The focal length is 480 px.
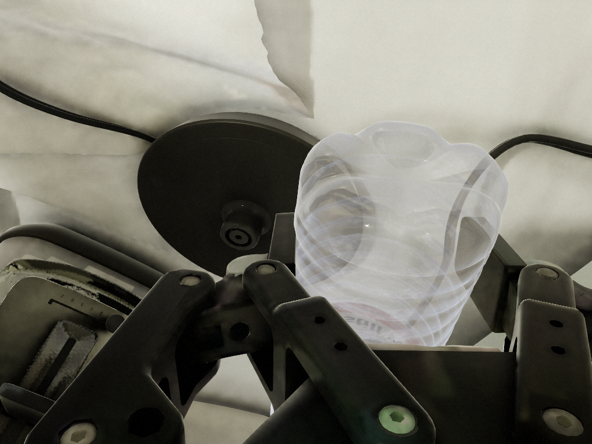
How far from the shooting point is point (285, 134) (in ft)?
0.826

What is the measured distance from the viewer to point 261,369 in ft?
0.400

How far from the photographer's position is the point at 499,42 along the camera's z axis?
216mm

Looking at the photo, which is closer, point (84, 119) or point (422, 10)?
point (422, 10)

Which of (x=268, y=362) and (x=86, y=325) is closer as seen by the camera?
(x=268, y=362)

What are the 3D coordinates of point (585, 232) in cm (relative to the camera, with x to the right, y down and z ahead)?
(16.7, 0.6, 27.9)

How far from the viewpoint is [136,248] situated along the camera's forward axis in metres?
0.383

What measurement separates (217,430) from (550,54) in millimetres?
469

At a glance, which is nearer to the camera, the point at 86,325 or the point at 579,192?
the point at 579,192

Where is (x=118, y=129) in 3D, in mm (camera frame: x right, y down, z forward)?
(-105, -54, 286)

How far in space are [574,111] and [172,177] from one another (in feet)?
0.709

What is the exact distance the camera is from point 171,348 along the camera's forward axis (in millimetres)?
101

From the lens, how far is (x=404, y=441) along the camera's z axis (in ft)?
0.228

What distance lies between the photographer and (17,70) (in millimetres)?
278

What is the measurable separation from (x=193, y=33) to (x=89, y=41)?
76 mm

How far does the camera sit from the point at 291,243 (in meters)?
0.142
